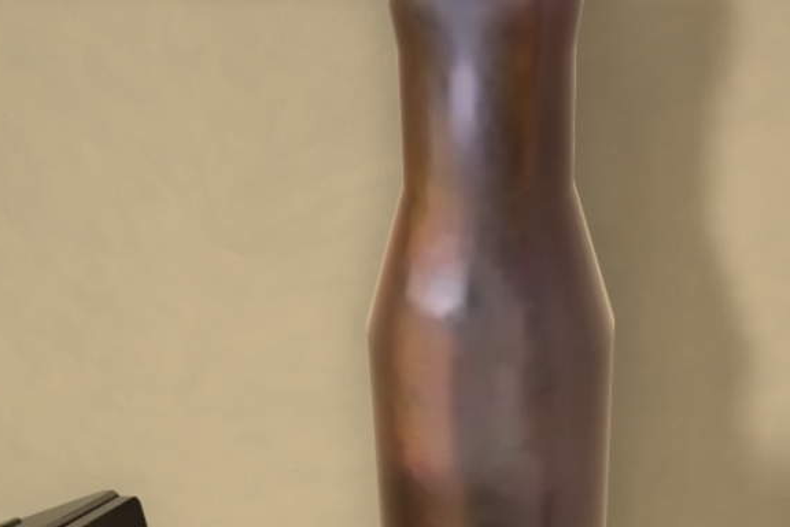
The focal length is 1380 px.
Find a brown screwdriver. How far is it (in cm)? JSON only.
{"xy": [497, 317], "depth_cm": 10.5}
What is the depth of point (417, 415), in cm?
11.0
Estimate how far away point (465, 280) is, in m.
0.10
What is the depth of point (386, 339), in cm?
11.0
